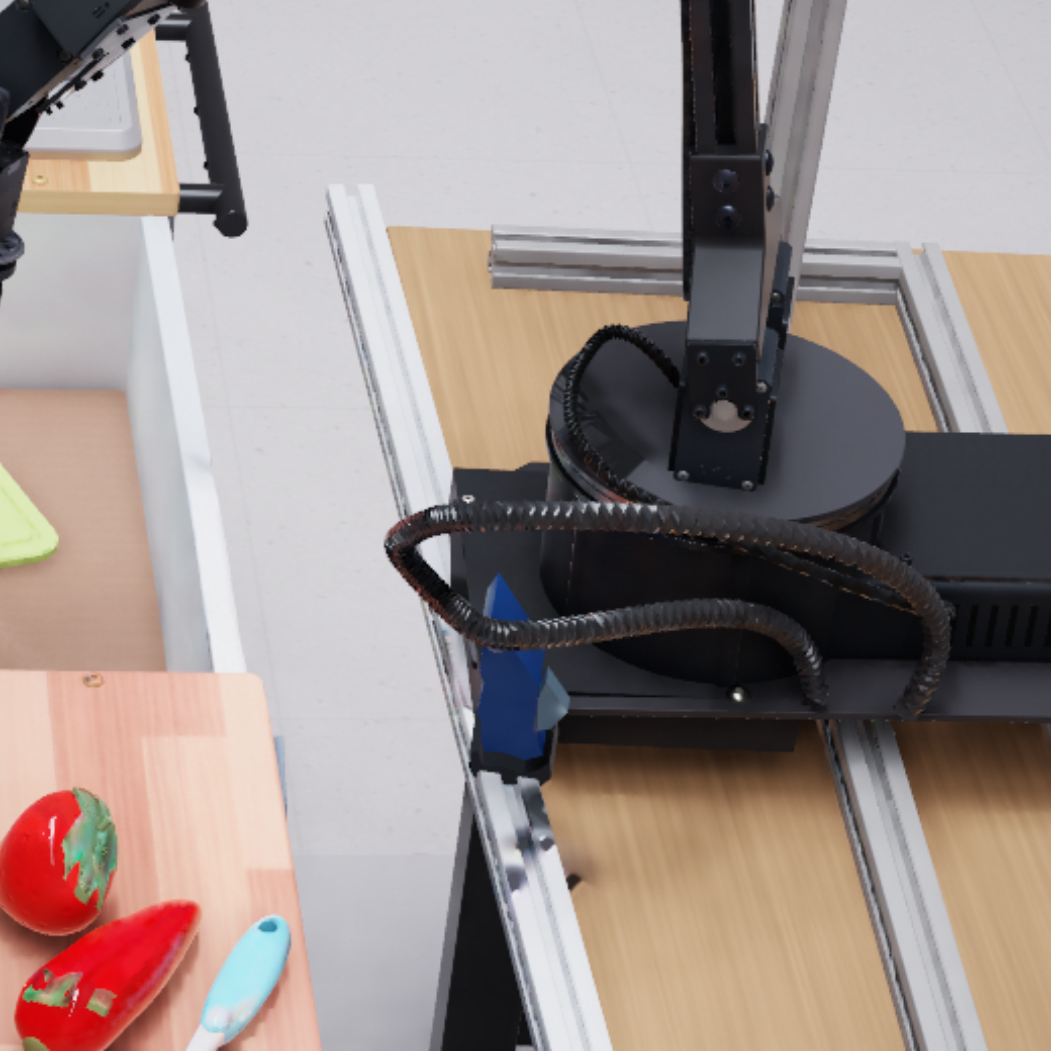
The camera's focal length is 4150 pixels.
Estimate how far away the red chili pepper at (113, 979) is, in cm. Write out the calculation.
Actual size ≈ 2.9 cm
Opposite edges: (75, 941), (143, 1009)
Apparent size = √((143 - 75)² + (1009 - 941)²) = 96 px
Distance from the camera = focal length · actual size / apparent size = 4150 · 2.9 / 96 = 125.4 cm
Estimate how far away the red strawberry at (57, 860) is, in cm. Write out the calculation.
Actual size ≈ 4.6 cm
Opposite edges: (25, 925), (91, 794)
Apparent size = √((91 - 25)² + (925 - 794)²) = 147 px
Distance from the camera = focal length · actual size / apparent size = 4150 · 4.6 / 147 = 129.9 cm
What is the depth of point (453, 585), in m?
1.476
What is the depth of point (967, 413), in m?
1.646
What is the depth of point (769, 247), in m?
1.408
